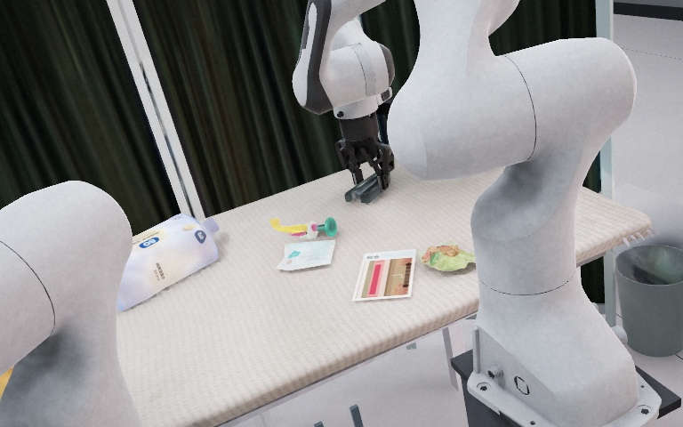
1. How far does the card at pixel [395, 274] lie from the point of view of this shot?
41.5 inches
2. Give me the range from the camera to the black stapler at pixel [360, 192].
52.2 inches
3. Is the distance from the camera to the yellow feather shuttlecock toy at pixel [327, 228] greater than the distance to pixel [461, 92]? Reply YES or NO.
YES
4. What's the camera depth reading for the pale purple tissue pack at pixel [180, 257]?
46.5 inches
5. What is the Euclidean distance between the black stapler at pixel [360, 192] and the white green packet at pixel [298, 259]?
9.7 inches
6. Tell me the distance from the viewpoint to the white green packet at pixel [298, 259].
45.0 inches
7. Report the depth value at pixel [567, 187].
25.7 inches
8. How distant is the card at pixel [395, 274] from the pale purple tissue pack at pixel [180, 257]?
15.7 inches
